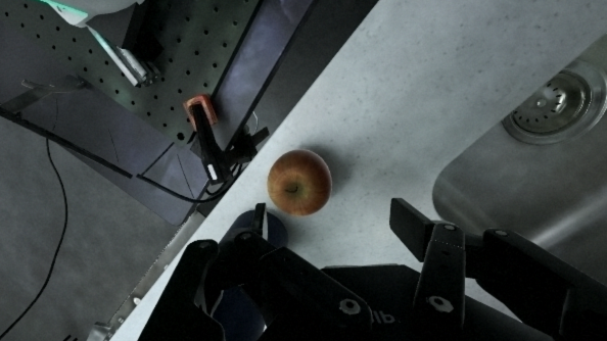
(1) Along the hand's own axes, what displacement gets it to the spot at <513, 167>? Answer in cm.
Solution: 31.0 to the right / 2.4 down / 18.3 forward
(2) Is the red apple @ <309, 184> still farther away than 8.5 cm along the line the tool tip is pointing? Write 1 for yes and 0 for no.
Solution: 0
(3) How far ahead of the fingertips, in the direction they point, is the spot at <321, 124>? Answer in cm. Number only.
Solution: 9.3
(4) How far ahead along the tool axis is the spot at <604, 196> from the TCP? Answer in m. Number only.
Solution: 0.155
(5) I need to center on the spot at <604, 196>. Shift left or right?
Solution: right
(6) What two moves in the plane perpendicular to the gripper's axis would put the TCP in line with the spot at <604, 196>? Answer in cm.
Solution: 41.7 to the right / 5.7 down
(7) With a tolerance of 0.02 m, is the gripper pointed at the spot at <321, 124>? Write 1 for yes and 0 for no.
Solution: 0
